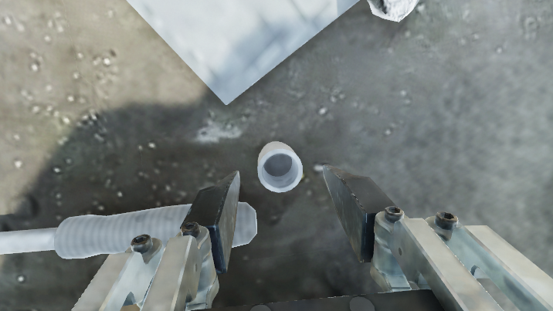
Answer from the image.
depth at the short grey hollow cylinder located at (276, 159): 168 millimeters
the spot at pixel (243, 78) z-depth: 167 millimeters
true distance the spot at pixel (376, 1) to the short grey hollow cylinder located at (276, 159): 109 millimeters
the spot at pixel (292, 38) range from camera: 164 millimeters
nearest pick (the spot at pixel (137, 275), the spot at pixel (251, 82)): the spot at pixel (137, 275)
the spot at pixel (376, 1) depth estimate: 143 millimeters
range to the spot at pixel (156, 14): 157 millimeters
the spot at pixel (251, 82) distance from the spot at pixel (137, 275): 136 millimeters
